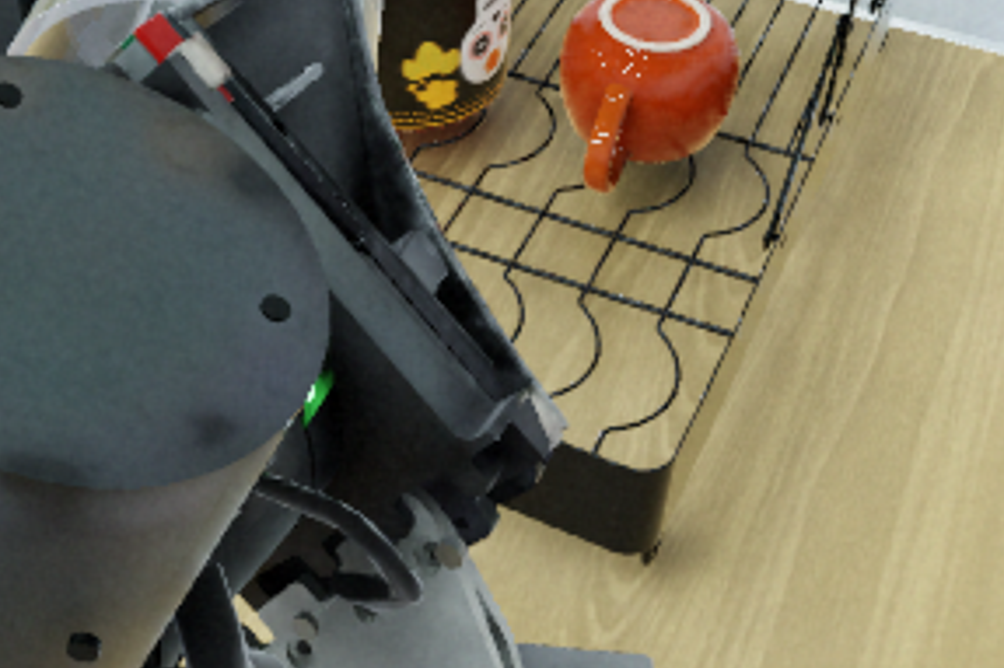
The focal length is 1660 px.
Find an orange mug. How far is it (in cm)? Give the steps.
Position in the image: (620, 96)
Edges: (563, 103), (737, 56)
Apparent span = sqrt((737 - 563)**2 + (103 - 56)**2) = 180 px
Real span ~ 8.3 cm
Depth = focal length * real span / apparent span = 1660 * 8.3 / 180 = 76.5 cm
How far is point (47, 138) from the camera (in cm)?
17.5
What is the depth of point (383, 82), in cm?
79.0
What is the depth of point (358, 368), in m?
0.26
